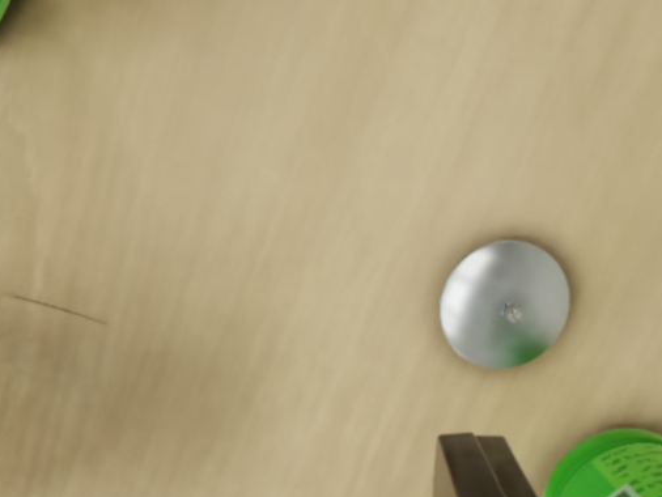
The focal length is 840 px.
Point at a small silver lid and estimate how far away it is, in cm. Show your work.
Position in the image: (505, 325)
Edges: (438, 304), (568, 304)
Apparent size = 568 − 438 = 130 px
Actual size ≈ 5.0 cm
Depth = focal length × actual size / apparent size = 840 × 5.0 / 130 = 32.3 cm
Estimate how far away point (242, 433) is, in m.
0.342
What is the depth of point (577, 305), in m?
0.333
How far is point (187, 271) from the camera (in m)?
0.320
